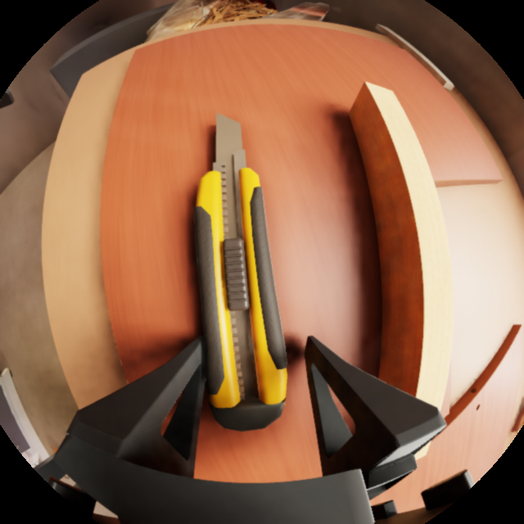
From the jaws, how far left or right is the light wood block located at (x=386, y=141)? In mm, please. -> right: 81 mm
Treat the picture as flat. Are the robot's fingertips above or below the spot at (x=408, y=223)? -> below
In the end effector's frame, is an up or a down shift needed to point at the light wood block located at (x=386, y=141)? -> up
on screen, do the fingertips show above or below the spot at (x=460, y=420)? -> above
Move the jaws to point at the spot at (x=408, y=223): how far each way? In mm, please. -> right: 80 mm; up: 65 mm
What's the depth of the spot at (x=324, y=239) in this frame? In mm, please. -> roughly 122 mm
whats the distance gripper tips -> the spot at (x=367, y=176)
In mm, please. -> roughly 134 mm
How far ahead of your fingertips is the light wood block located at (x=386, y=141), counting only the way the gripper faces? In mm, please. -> roughly 39 mm
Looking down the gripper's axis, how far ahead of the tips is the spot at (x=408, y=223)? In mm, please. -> roughly 10 mm
